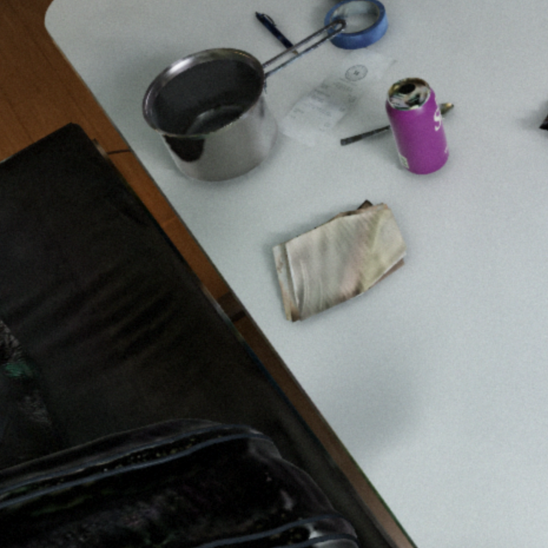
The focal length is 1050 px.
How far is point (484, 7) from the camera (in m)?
1.571
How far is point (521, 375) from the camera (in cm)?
115.8
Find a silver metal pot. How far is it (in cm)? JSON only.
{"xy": [220, 114], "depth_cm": 153.5}
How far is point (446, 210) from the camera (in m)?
1.333
